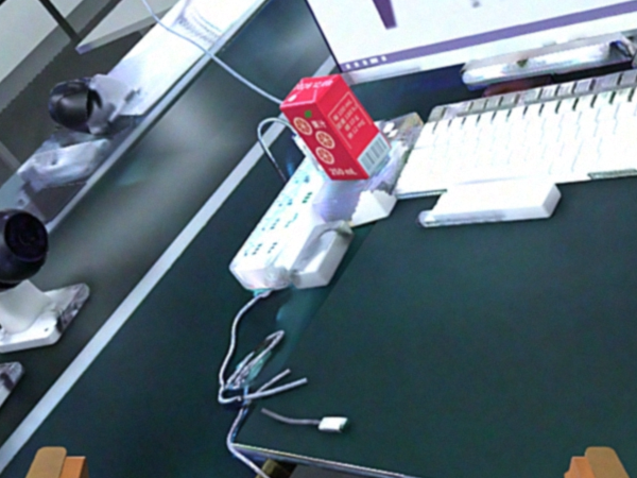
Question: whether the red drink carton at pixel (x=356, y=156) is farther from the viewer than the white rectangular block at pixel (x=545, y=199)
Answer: yes

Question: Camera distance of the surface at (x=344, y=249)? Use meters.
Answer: 1.084 metres

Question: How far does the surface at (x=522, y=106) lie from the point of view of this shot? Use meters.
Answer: 1.035 metres

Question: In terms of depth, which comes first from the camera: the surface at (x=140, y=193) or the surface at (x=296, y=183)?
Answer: the surface at (x=296, y=183)

